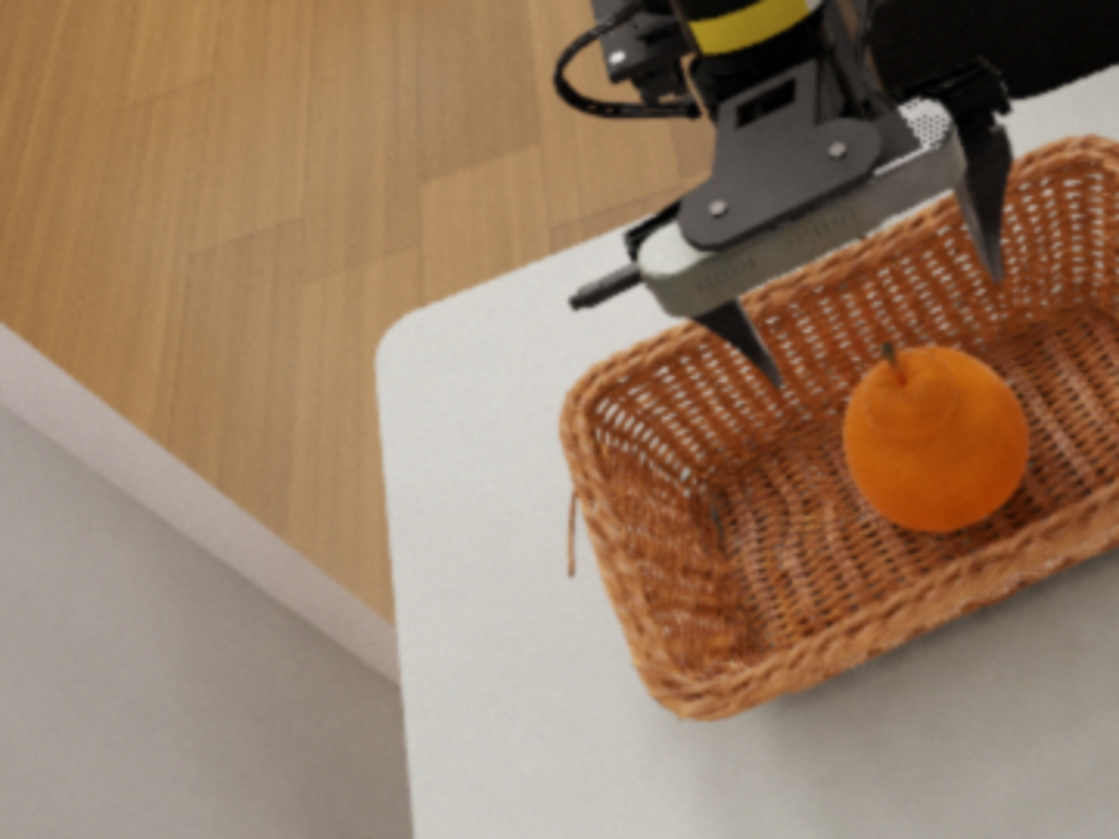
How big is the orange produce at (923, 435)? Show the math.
Physical size ~ 8.2 cm
Edge pixels: (851, 399), (1019, 483)
Apparent size = sqrt((1019 - 851)**2 + (483 - 399)**2) = 188 px
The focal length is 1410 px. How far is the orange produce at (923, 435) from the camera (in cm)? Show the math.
Depth = focal length * physical size / apparent size = 1410 * 8.2 / 188 = 61.5 cm
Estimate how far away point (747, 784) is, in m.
0.63
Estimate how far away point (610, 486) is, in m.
0.65
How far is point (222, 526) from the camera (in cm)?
114.2
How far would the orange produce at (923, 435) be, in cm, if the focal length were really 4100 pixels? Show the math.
Depth = focal length * physical size / apparent size = 4100 * 8.2 / 188 = 178.8 cm
